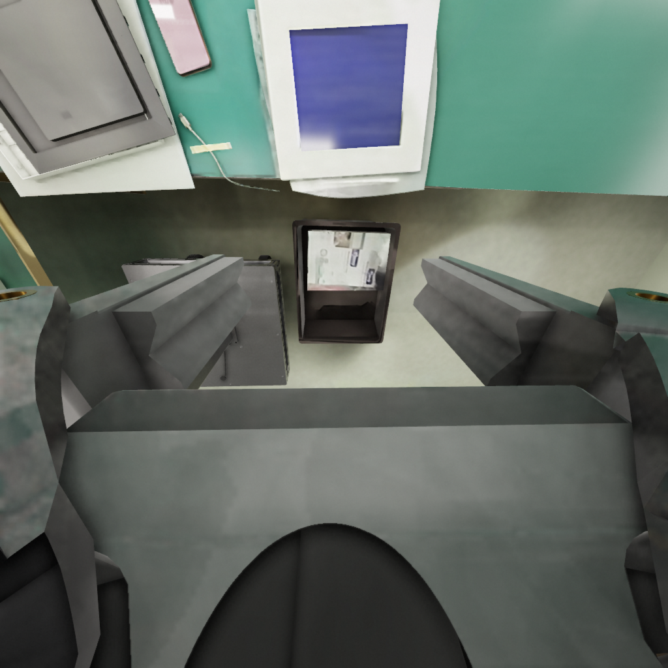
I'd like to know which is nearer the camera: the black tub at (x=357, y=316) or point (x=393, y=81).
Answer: Point (x=393, y=81).
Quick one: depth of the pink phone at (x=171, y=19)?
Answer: 14.9 inches.
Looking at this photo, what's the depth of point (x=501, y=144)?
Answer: 19.4 inches.
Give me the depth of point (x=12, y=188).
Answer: 41.0 inches.
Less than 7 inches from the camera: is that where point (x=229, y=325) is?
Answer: Yes.
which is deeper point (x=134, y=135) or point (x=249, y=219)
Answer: Point (x=249, y=219).
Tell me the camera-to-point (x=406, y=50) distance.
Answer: 15.5 inches.
